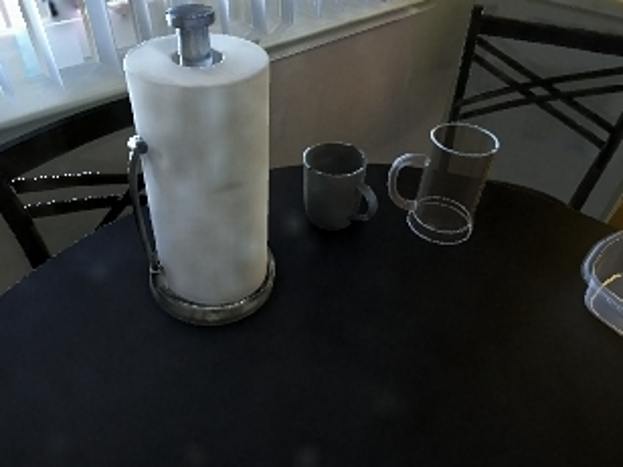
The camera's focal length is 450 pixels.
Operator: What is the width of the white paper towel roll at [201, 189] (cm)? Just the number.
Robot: 12.4
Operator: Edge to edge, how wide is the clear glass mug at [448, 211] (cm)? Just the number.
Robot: 12.5
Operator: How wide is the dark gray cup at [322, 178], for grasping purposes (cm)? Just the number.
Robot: 8.7
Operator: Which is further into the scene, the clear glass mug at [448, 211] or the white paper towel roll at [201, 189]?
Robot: clear glass mug
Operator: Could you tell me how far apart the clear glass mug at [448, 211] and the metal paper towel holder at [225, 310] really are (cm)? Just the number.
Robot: 32.8
